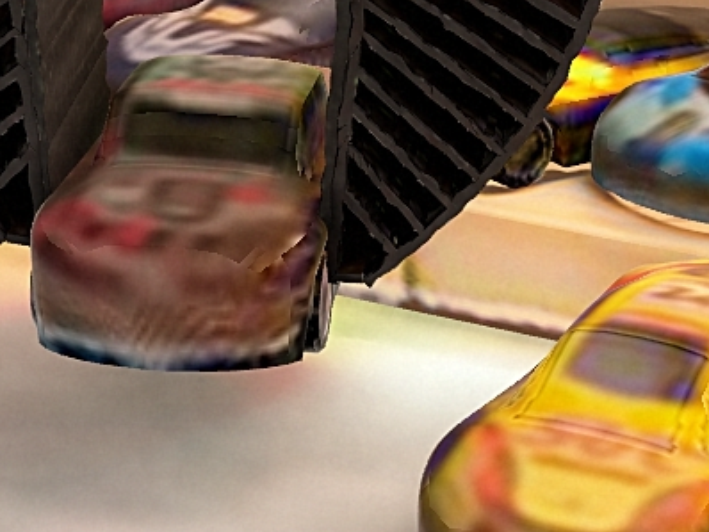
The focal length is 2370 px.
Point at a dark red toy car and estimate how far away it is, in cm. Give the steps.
Position in the image: (212, 157)
Endpoints: (37, 212), (318, 212)
Apparent span = 318 - 37 = 281 px
True span ≈ 2.8 cm
Depth = focal length · true span / apparent span = 2370 · 2.8 / 281 = 23.6 cm
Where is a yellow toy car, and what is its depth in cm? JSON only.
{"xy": [542, 506], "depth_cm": 22.1}
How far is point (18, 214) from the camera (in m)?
0.25
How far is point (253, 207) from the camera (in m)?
0.24
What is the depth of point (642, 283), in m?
0.25
